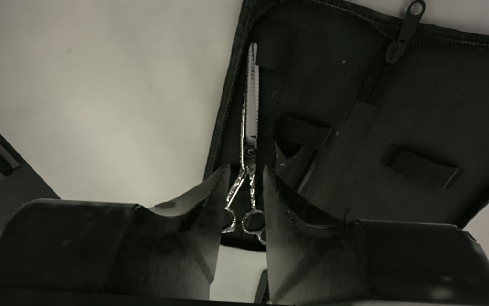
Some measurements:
1. How deep is the black hair clip located at <282, 161> relative to the fingertips, in the gripper's pointing direction in centimeters?
1.7 centimeters
2. my fingertips and the silver scissors located at <247, 158>, less than 3.5 centimeters apart?
A) Yes B) No
A
3. how far is the hand from the point at <109, 184> at the finger tips
A) 3.5 centimeters B) 14.8 centimeters C) 7.2 centimeters
B
4. how far is the hand from the point at <280, 101> at the finger tips
A) 5.4 centimeters B) 3.0 centimeters C) 9.6 centimeters D) 17.2 centimeters
A
5. How far to the side of the end effector does the black hair clip located at <282, 161> lie?
A) 2.8 centimeters left B) 2.8 centimeters right
B
